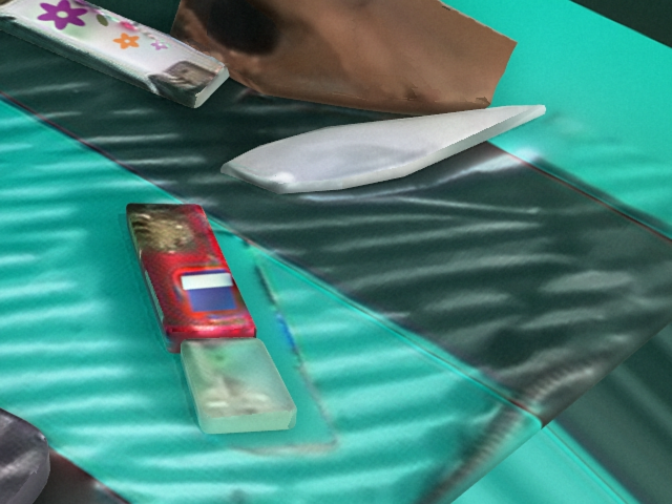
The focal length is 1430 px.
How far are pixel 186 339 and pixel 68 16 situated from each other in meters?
0.150

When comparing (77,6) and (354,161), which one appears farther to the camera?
(77,6)

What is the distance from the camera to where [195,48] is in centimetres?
46.6

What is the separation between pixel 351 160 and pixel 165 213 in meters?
0.062

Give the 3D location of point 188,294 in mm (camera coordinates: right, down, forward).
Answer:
(-39, 11, 384)

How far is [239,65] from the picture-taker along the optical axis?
461 mm

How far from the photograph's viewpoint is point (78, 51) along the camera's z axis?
0.463 metres

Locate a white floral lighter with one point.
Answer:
(184, 71)

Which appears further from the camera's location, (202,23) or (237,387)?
(202,23)

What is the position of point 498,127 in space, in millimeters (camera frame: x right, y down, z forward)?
(51, -39, 452)

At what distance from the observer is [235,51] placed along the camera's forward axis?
46.2 cm

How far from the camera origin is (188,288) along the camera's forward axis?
386 millimetres

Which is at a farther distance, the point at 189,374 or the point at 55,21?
the point at 55,21

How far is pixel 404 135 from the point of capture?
441 mm

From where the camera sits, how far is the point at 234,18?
1.514 feet

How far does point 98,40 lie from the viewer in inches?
18.36

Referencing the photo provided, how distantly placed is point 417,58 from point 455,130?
2.9 centimetres
